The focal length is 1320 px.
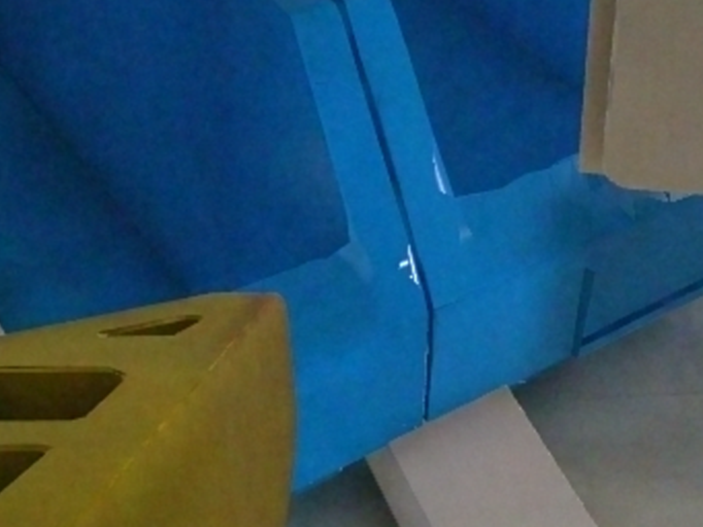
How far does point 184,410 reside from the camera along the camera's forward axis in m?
0.070

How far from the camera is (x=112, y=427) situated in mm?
66

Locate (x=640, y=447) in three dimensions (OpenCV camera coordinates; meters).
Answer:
(0.070, 0.045, 0.317)

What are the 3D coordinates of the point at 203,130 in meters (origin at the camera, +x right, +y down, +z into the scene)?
(-0.034, -0.031, 0.311)

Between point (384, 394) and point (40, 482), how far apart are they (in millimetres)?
219

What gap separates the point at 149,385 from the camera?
7.3 cm

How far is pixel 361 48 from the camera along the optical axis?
259mm

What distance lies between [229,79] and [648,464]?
133mm

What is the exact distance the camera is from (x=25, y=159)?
404 mm

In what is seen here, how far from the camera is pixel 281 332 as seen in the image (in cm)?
9.6

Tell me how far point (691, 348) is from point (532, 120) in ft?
0.355

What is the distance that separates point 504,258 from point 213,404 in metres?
0.204

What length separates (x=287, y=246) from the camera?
290 mm

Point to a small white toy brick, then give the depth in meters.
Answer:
[679, 11], 0.119 meters

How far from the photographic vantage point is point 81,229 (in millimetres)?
379
